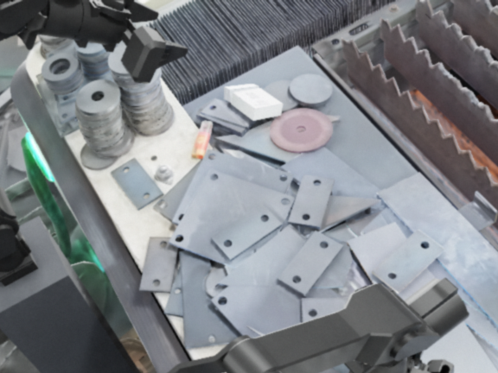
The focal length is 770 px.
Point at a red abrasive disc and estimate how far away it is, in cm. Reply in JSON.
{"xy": [285, 142], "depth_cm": 129.0}
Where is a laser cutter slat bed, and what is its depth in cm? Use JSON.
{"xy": [475, 120], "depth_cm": 130.5}
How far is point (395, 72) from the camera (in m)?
1.640
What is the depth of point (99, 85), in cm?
127.2
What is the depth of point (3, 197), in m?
1.151
